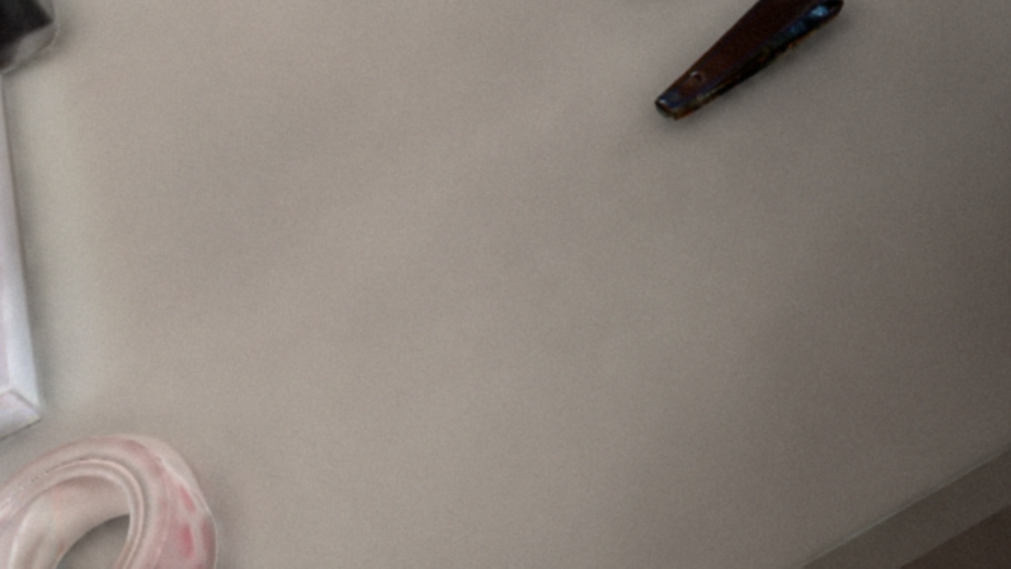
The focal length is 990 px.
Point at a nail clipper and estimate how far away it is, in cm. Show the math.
Pixel: (728, 62)
Edges: (728, 30), (764, 68)
Size in the image = sqrt((764 - 728)^2 + (68 - 30)^2) = 52 px
Actual size: about 1.2 cm
Depth = focal length * actual size / size in the image = 990 * 1.2 / 52 = 22.8 cm
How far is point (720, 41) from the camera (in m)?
0.23
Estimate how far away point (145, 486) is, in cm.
17.4
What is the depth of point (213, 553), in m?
0.18
